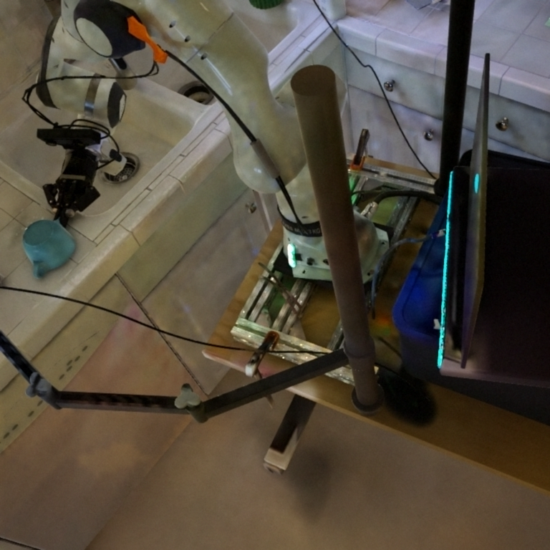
The distance from the spot at (179, 171) to the teal cup located at (37, 238) is 33 centimeters.
Between the spot at (179, 171) and the spot at (170, 80), the one closer to the camera is the spot at (179, 171).
Along the optical axis, the spot at (424, 461) is offset behind the spot at (61, 36) by 71 centimeters.
From the viewpoint of this photo, the teal cup located at (37, 238) is 124 centimeters away.
From the viewpoint of this photo, the spot at (425, 39) is 144 centimeters away.
